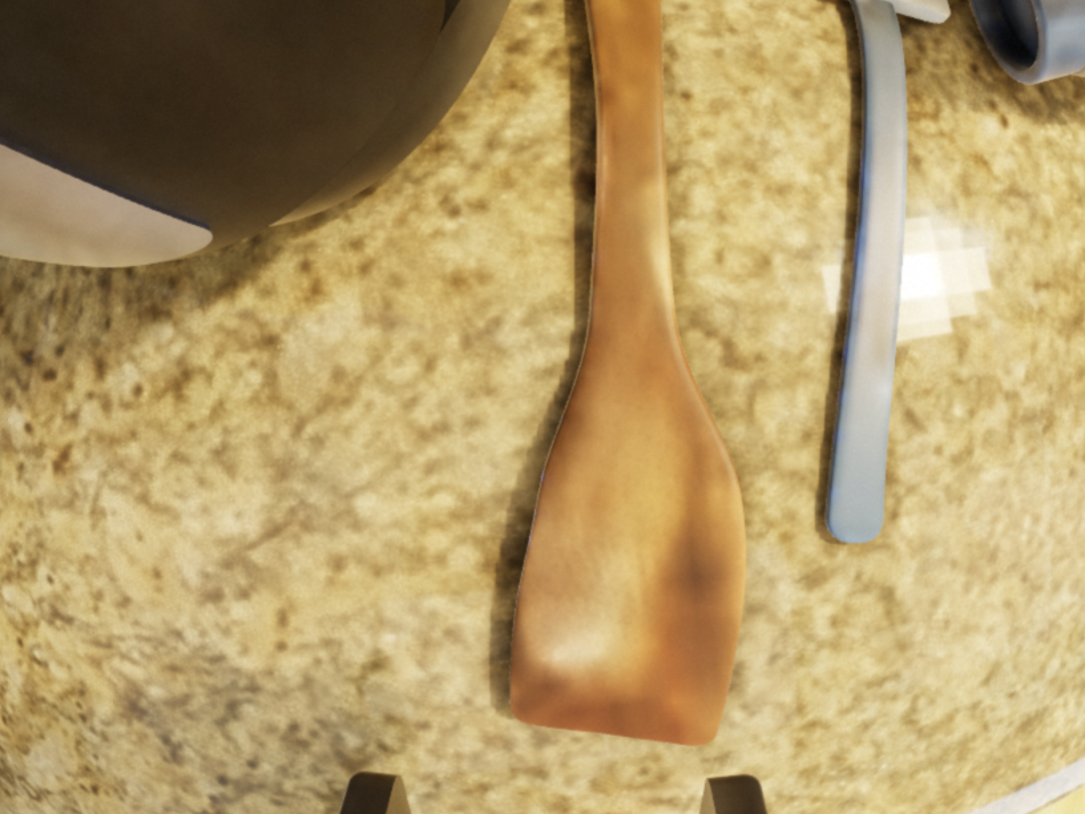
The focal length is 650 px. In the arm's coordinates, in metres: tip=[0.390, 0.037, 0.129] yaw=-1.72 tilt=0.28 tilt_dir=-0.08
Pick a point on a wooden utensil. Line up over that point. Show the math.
Wooden utensil: pixel (668, 643)
Going straight down, the gripper lands at: (569, 615)
Error right in the picture ≈ 0.028 m
Error up in the picture ≈ -0.010 m
Picture right, in the arm's axes = (cos(yaw), sin(yaw)) = (cos(-1.72), sin(-1.72)) = (-0.149, -0.989)
Picture up, in the arm's axes = (-sin(yaw), cos(yaw)) = (0.989, -0.149)
Move = error right × picture right + error up × picture up = 0.028 × (-0.149, -0.989) + (-0.010) × (0.989, -0.149) = (-0.014, -0.026) m
Target = tip + move = (0.390, 0.037) + (-0.014, -0.026) = (0.376, 0.011) m
Length of the move = √((-0.014)² + (-0.026)²) = 0.030 m
Lined up to begin with (within 0.02 m)? 0.030 ≥ 0.02, so no
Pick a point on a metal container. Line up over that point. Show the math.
Metal container: pixel (1073, 0)
Going straight down, the gripper lands at: (569, 615)
Error right in the picture ≈ 0.156 m
Error up in the picture ≈ 0.180 m
Picture right, in the arm's axes = (cos(yaw), sin(yaw)) = (cos(-1.72), sin(-1.72)) = (-0.149, -0.989)
Picture up, in the arm's axes = (-sin(yaw), cos(yaw)) = (0.989, -0.149)
Move = error right × picture right + error up × picture up = 0.156 × (-0.149, -0.989) + 0.180 × (0.989, -0.149) = (0.155, -0.181) m
Target = tip + move = (0.390, 0.037) + (0.155, -0.181) = (0.545, -0.144) m
Length of the move = √(0.155² + (-0.181)²) = 0.238 m
Lined up to begin with (within 0.02 m)? 0.238 ≥ 0.02, so no
